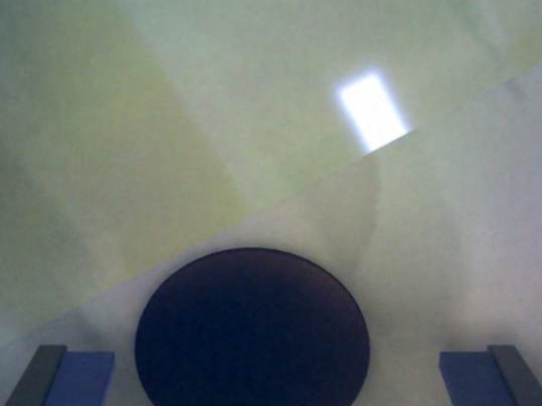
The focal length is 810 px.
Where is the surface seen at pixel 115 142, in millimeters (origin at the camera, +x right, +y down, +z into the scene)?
(-25, -10, 131)

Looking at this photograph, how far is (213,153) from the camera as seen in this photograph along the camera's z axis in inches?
5.19

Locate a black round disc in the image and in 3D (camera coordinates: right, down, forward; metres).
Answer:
(238, 324), at (-0.006, 0.021, 0.141)

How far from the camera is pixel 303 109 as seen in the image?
0.423 ft

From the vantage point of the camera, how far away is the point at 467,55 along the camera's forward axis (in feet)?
0.414

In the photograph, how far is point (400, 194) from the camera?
0.135 meters

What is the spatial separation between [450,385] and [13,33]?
3.33 inches

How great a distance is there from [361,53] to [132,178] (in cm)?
4.2

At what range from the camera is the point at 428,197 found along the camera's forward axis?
135 mm

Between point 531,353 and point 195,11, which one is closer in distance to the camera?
point 195,11

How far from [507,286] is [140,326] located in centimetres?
6.5

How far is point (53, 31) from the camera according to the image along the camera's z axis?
12.4cm

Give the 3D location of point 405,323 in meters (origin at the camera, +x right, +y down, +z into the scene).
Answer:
(0.024, 0.021, 0.144)

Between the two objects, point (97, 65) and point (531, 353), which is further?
point (531, 353)

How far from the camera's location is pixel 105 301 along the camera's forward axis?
14.2 cm

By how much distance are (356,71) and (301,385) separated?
0.189 feet

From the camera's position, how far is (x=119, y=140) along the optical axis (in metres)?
0.131
